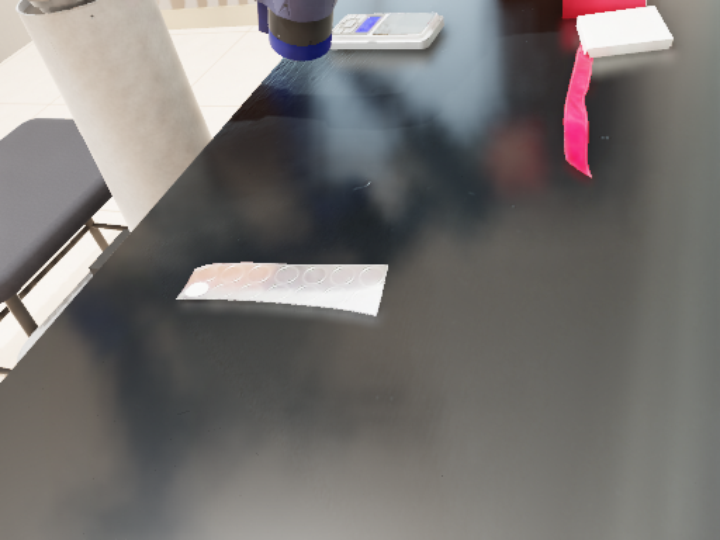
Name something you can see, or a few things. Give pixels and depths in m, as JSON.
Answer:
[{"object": "silver digital scale", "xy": [360, 26], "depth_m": 0.739}, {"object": "white square box", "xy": [637, 37], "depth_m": 0.611}, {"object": "silver strip", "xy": [359, 279], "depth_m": 0.460}, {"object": "red ribbon", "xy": [571, 123], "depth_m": 0.546}]

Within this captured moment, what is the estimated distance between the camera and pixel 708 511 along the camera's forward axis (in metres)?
0.303

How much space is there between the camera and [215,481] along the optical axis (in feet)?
1.199

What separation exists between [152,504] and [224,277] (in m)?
0.174

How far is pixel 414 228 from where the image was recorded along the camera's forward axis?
0.491 m

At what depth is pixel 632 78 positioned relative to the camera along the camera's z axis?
0.583m

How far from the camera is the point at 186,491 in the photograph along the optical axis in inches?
14.35

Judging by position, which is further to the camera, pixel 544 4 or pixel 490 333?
pixel 544 4

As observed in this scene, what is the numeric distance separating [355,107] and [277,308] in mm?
262

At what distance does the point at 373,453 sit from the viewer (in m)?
0.359

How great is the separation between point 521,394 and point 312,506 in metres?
0.125

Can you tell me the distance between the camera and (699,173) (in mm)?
473

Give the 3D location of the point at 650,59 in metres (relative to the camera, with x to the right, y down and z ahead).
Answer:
(0.255, -0.185, 0.599)

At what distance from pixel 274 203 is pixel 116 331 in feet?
0.522

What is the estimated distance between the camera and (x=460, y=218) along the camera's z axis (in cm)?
48.9

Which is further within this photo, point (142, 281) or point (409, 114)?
point (409, 114)

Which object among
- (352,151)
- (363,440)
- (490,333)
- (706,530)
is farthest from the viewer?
(352,151)

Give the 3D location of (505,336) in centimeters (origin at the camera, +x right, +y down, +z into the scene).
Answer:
(8.5, 3.9, 40.0)
